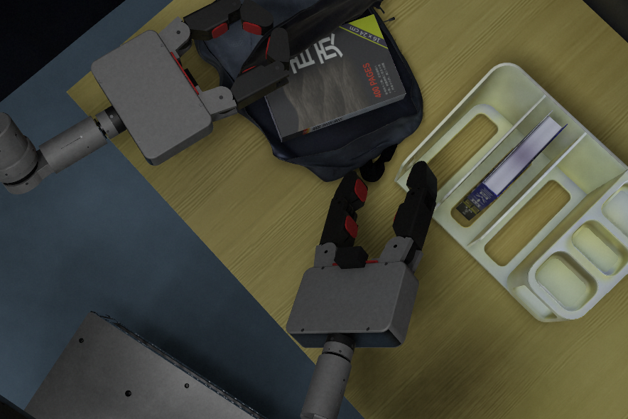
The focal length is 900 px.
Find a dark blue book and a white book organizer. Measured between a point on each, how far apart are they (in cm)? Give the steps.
Dark blue book: pixel (495, 185), depth ≈ 136.0 cm
White book organizer: pixel (498, 98), depth ≈ 157.6 cm
Offset in the image plane ≈ 15.7 cm
Depth offset = 157.6 - 136.0 = 21.6 cm
Distance = √(offset in the image plane² + depth offset²) = √(15.7² + 21.6²) = 26.7 cm
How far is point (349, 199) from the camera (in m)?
1.42
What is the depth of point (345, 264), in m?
1.30
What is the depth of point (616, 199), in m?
1.43
